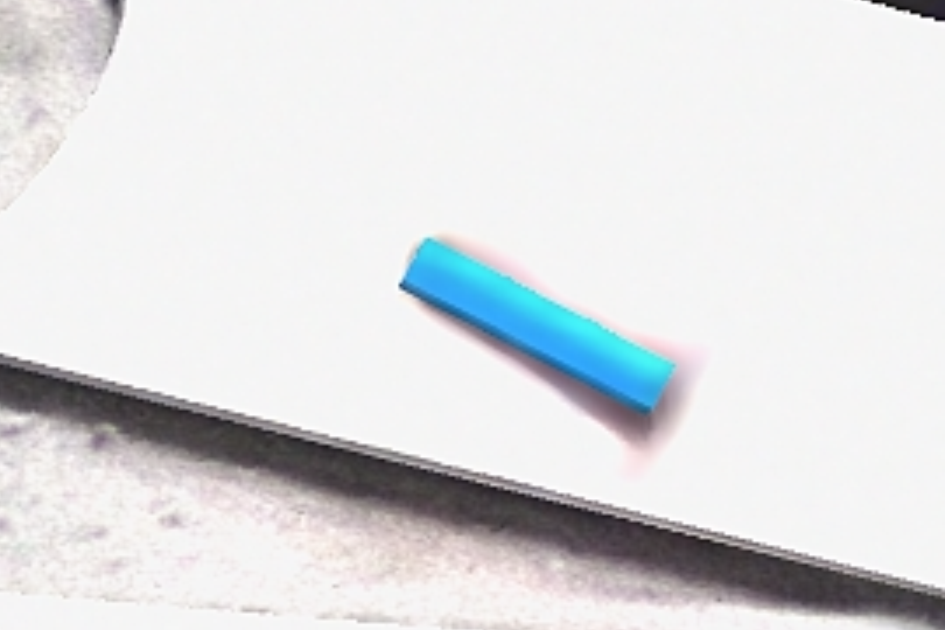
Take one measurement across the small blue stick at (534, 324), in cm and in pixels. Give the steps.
Physical span ≈ 10.2 cm
Edge pixels: (413, 262), (660, 389)
Span in the image = √((660 − 413)² + (389 − 262)²) = 278 px
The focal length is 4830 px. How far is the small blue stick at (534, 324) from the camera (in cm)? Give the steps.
Distance from the camera = focal length × physical span ÷ span in the image = 4830 × 10.2 ÷ 278 = 177.2 cm
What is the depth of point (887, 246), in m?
1.827
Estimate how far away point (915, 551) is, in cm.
179.5
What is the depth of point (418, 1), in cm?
180.3
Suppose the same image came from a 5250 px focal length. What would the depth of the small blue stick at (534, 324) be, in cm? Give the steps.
Distance from the camera = focal length × physical span ÷ span in the image = 5250 × 10.2 ÷ 278 = 192.6 cm
